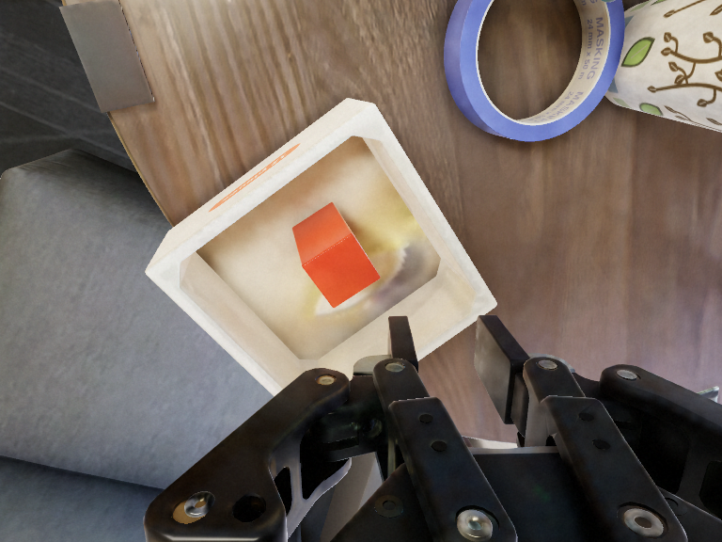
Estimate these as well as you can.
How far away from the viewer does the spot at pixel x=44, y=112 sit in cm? About 112.6 cm
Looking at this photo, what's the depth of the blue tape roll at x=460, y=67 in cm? About 24.5 cm
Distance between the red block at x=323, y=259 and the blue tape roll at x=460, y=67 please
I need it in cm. About 12.6 cm
